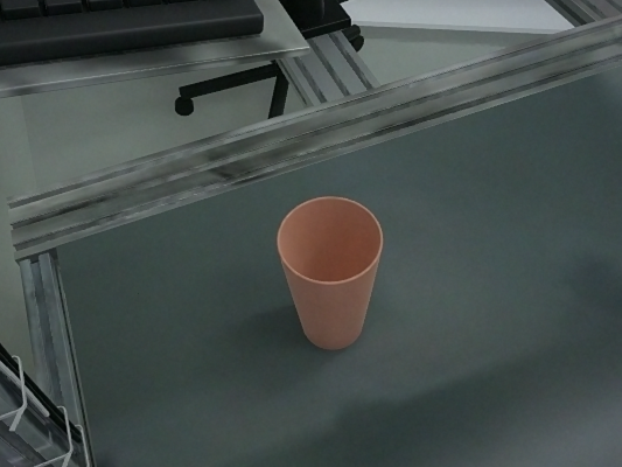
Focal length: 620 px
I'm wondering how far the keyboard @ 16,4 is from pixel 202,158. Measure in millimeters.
Looks like 407 millimetres.
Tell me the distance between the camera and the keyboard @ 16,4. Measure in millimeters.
About 287 millimetres.
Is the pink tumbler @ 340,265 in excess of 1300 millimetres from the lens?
No
